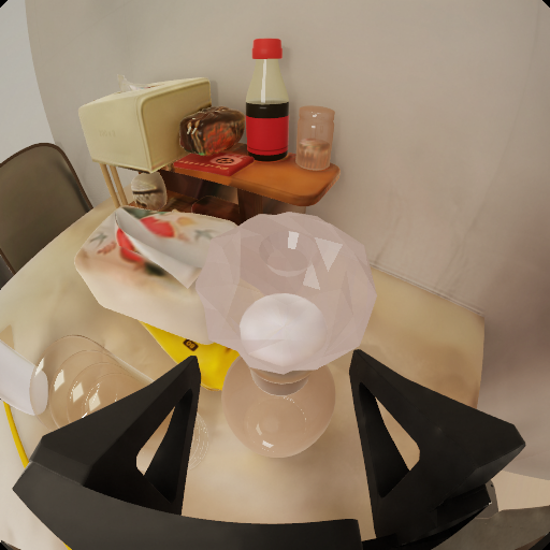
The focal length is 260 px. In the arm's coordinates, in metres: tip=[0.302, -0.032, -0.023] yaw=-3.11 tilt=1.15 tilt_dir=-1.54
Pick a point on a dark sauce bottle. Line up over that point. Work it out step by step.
Dark sauce bottle: at (261, 89)
Spot straight below the gripper: (274, 370)
Offset right in the image ~ -0.012 m
Offset up in the image ~ 0.262 m
Image right, in the arm's axes = (cos(yaw), sin(yaw)) = (cos(-3.11), sin(-3.11)) = (-1.000, -0.032)
Image up, in the arm's axes = (-sin(yaw), cos(yaw)) = (0.032, -1.000)
Move = offset right * image right + offset up * image up = -0.012 * (-1.000, -0.032) + 0.262 * (0.032, -1.000) = (0.020, -0.262) m
Target = tip + move = (0.302, -0.032) + (0.020, -0.262) = (0.322, -0.294) m
Length of the move = sqrt(0.020**2 + (-0.262)**2) = 0.263 m
Lined up to begin with (within 0.02 m)? 0.263 >= 0.02, so no
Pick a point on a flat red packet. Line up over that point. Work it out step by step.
Flat red packet: at (219, 168)
Spot straight below the gripper: (274, 370)
Offset right in the image ~ -0.060 m
Offset up in the image ~ 0.231 m
Image right, in the arm's axes = (cos(yaw), sin(yaw)) = (cos(-3.11), sin(-3.11)) = (-1.000, -0.032)
Image up, in the arm's axes = (-sin(yaw), cos(yaw)) = (0.032, -1.000)
Move = offset right * image right + offset up * image up = -0.060 * (-1.000, -0.032) + 0.231 * (0.032, -1.000) = (0.067, -0.229) m
Target = tip + move = (0.302, -0.032) + (0.067, -0.229) = (0.369, -0.261) m
Length of the move = sqrt(0.067**2 + (-0.229)**2) = 0.239 m
Lined up to begin with (within 0.02 m)? 0.239 >= 0.02, so no
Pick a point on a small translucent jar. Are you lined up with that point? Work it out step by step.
Small translucent jar: at (315, 131)
Spot straight below the gripper: (274, 370)
Offset right in the image ~ 0.045 m
Offset up in the image ~ 0.236 m
Image right, in the arm's axes = (cos(yaw), sin(yaw)) = (cos(-3.11), sin(-3.11)) = (-1.000, -0.032)
Image up, in the arm's axes = (-sin(yaw), cos(yaw)) = (0.032, -1.000)
Move = offset right * image right + offset up * image up = 0.045 * (-1.000, -0.032) + 0.236 * (0.032, -1.000) = (-0.037, -0.237) m
Target = tip + move = (0.302, -0.032) + (-0.037, -0.237) = (0.265, -0.269) m
Length of the move = sqrt((-0.037)**2 + (-0.237)**2) = 0.240 m
Lined up (within 0.02 m)? 0.240 >= 0.02, so no
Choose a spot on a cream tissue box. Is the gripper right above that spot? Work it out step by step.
Cream tissue box: at (152, 139)
Spot straight below the gripper: (274, 370)
Offset right in the image ~ -0.145 m
Offset up in the image ~ 0.255 m
Image right, in the arm's axes = (cos(yaw), sin(yaw)) = (cos(-3.11), sin(-3.11)) = (-1.000, -0.032)
Image up, in the arm's axes = (-sin(yaw), cos(yaw)) = (0.032, -1.000)
Move = offset right * image right + offset up * image up = -0.145 * (-1.000, -0.032) + 0.255 * (0.032, -1.000) = (0.153, -0.250) m
Target = tip + move = (0.302, -0.032) + (0.153, -0.250) = (0.455, -0.282) m
Length of the move = sqrt(0.153**2 + (-0.250)**2) = 0.293 m
Lined up (within 0.02 m)? 0.293 >= 0.02, so no
